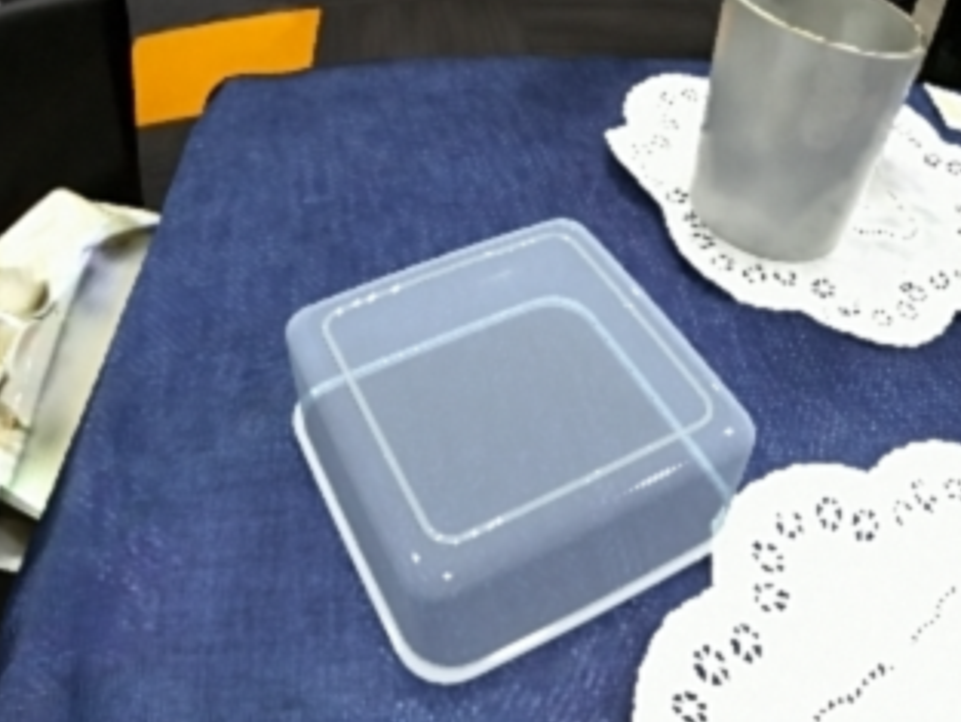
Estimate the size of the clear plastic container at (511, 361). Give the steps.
Physical size ≈ 13.4 cm
Edge pixels: (335, 519), (693, 347)
Size in pixels = sqrt((693 - 335)^2 + (519 - 347)^2) = 397 px
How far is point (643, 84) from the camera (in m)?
0.431
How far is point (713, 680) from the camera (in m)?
0.241
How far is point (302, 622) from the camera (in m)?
0.244
